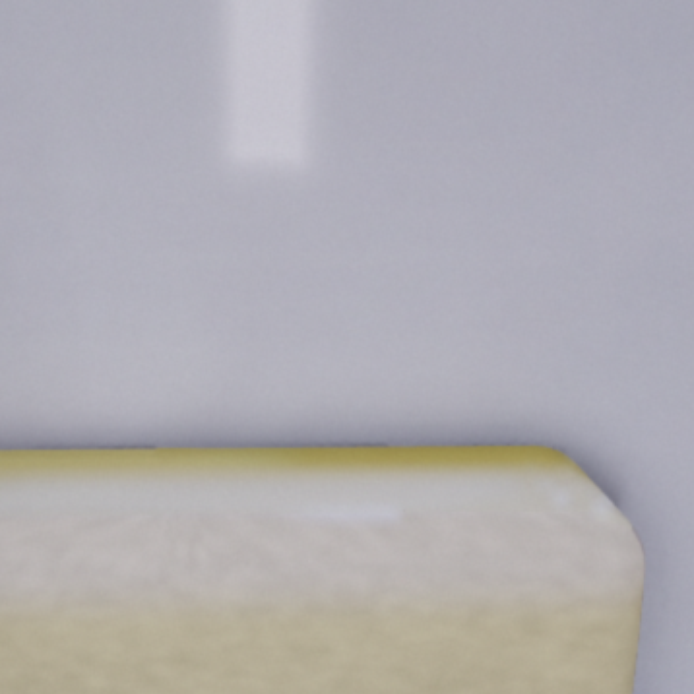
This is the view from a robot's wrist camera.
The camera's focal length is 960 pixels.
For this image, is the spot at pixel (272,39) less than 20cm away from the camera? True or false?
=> true
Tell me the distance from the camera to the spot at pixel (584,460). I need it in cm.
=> about 9.0cm
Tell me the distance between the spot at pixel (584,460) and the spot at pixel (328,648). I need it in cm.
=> about 3.1cm
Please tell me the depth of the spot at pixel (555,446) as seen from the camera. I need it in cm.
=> about 9.0cm
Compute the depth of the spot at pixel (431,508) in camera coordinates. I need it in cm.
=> about 7.7cm
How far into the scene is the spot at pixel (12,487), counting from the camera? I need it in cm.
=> about 8.2cm
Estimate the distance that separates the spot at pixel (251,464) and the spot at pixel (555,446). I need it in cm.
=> about 2.9cm
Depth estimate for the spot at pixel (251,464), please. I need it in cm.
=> about 8.5cm
